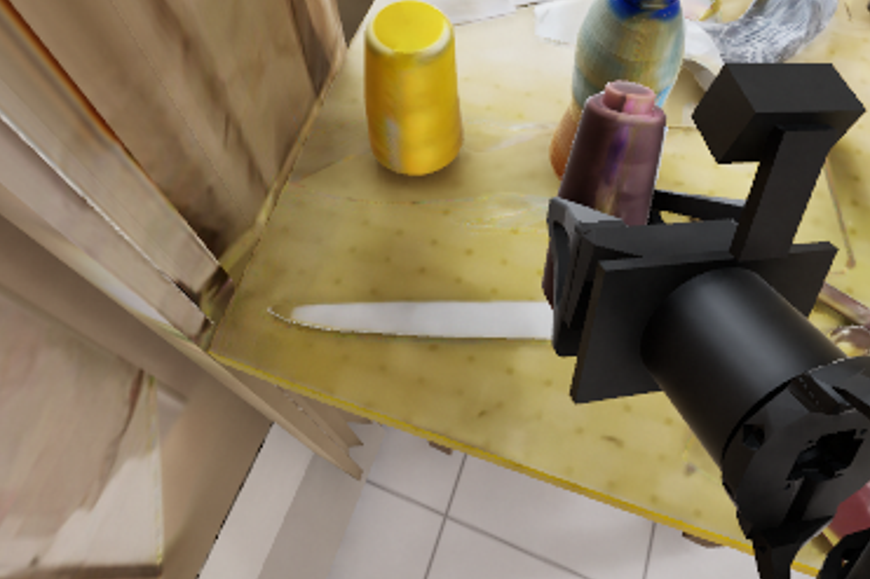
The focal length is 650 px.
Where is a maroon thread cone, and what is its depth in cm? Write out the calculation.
Pixel: (603, 144)
Edge pixels: (574, 136), (658, 161)
Span in the image = √((658 − 574)² + (161 − 136)²) = 88 px
True span ≈ 4.1 cm
Depth = focal length × true span / span in the image = 650 × 4.1 / 88 = 30.3 cm
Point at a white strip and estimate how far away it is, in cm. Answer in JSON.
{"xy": [463, 327], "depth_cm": 42.4}
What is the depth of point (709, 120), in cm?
21.6
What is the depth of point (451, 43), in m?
0.388
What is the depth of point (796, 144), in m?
0.203
